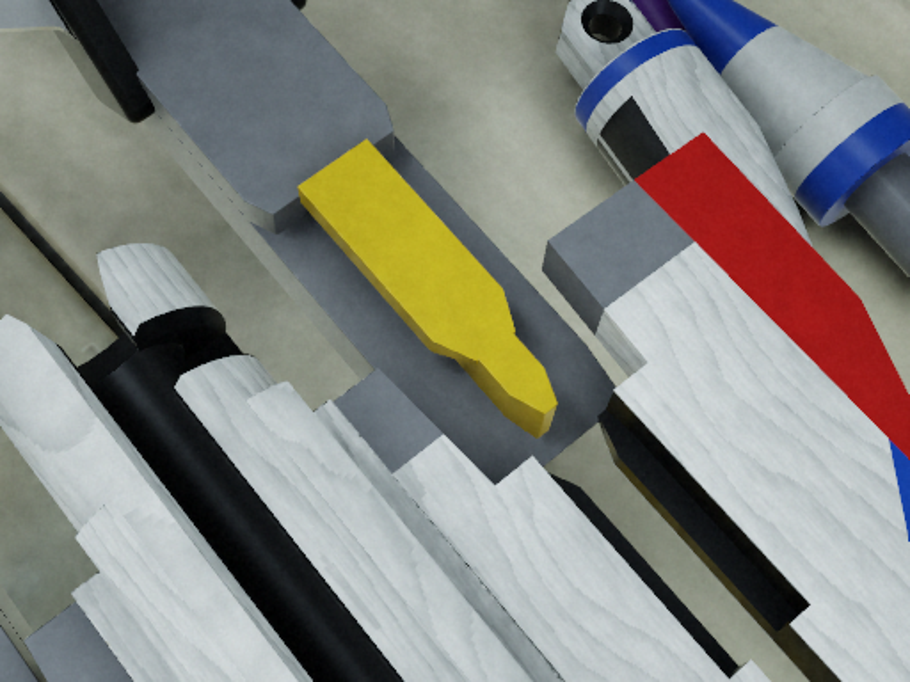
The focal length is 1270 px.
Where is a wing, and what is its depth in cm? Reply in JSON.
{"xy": [781, 395], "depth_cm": 21.4}
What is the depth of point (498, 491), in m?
0.205
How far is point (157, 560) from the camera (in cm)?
17.0
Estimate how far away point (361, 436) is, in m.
0.208
